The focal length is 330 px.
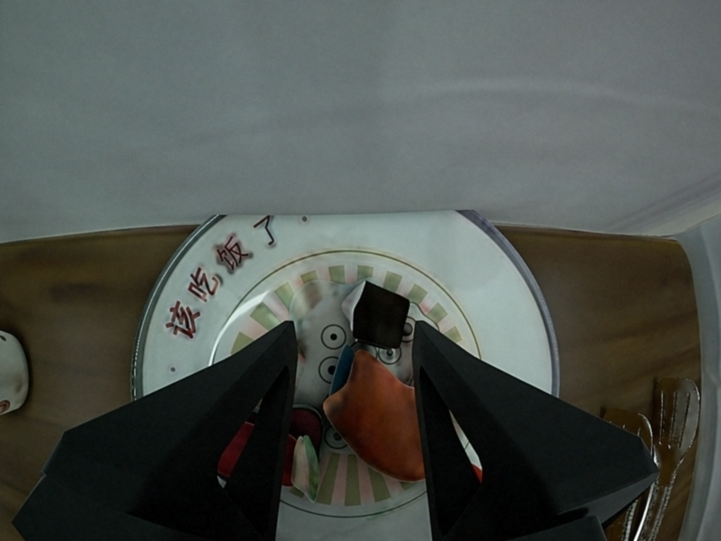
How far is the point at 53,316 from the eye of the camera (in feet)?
0.416

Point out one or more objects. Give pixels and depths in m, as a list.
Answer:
- shrimp sushi [366, 384]: 0.111 m

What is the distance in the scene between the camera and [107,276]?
0.137 m

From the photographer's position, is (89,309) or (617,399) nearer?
(89,309)

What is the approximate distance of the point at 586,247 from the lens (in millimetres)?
178

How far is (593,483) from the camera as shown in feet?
0.081

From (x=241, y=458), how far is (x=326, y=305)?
0.248 ft

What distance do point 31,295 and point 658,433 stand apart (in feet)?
1.400

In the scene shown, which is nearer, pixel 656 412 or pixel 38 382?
pixel 38 382

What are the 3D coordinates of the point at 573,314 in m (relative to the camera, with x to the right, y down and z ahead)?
(0.126, 0.026, 0.166)

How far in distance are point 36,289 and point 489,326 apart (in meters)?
0.253

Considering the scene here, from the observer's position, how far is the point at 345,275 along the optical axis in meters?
0.142

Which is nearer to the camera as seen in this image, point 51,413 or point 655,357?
point 51,413

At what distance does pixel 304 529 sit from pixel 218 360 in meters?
0.085

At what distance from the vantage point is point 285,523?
0.365ft

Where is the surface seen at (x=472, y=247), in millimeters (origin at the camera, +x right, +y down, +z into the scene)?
(51, -10, 143)

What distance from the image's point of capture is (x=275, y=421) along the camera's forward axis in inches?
3.19

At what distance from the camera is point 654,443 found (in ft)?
0.487
